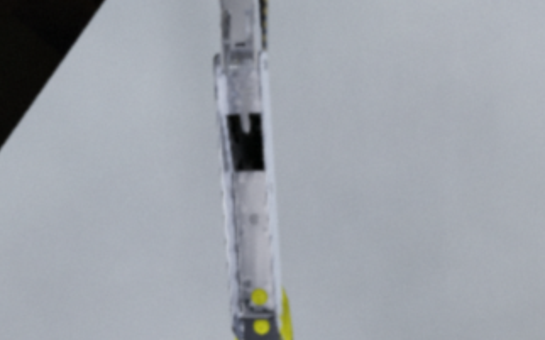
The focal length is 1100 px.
Question: what is distance of point [183, 286] to the camera
Answer: It's about 513 millimeters away.

Question: what is distance of point [195, 132] to the camera
Answer: It's about 530 millimeters away.

Question: what is distance of point [273, 124] to the camera
Answer: It's about 522 millimeters away.

Question: what is distance of point [261, 112] to the camera
Answer: It's about 319 millimeters away.

Question: what is distance of point [540, 142] to the camera
Answer: It's about 490 millimeters away.

Question: what is distance of point [137, 41] to the camera
Answer: It's about 548 millimeters away.

